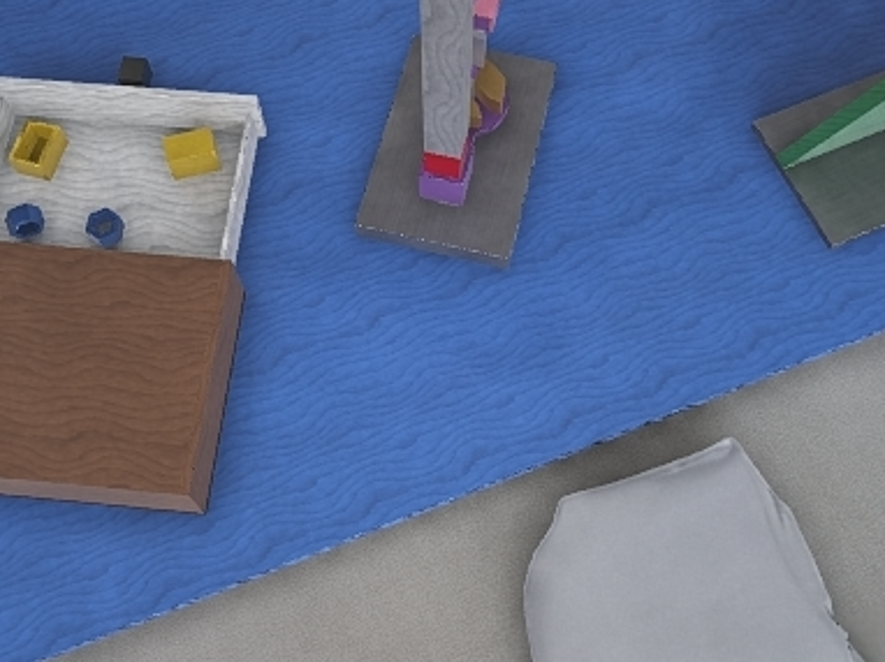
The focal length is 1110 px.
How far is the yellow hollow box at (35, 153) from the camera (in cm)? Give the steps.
Physical size ≈ 3.6 cm
Edge pixels: (26, 175), (49, 125)
Apparent size = √((49 - 26)² + (175 - 125)²) = 55 px
Depth = focal length × physical size / apparent size = 1110 × 3.6 / 55 = 72.7 cm
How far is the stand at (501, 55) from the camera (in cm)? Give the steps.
Physical size ≈ 9.8 cm
Edge pixels: (415, 34), (555, 69)
Apparent size = √((555 - 415)² + (69 - 34)²) = 144 px
Depth = focal length × physical size / apparent size = 1110 × 9.8 / 144 = 75.5 cm
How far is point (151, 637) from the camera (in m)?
0.64
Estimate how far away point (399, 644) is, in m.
0.63
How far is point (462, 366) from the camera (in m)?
0.68
